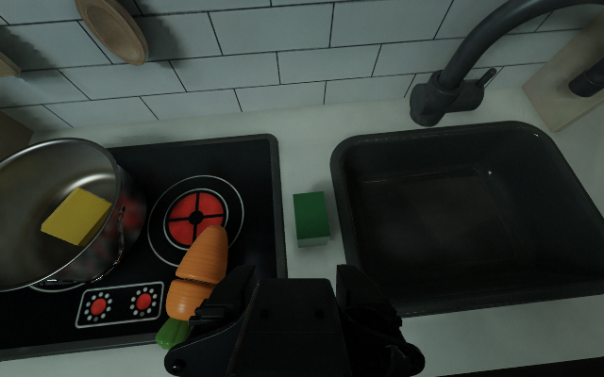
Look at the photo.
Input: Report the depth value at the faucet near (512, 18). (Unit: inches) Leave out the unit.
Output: 6.6
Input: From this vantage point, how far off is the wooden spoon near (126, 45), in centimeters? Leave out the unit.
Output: 18.0
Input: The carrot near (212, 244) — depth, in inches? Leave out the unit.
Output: 7.3
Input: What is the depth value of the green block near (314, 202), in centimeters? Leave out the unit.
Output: 19.5
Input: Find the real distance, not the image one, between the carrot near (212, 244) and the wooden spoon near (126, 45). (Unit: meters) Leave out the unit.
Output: 0.165
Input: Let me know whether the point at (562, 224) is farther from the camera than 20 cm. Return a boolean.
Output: true
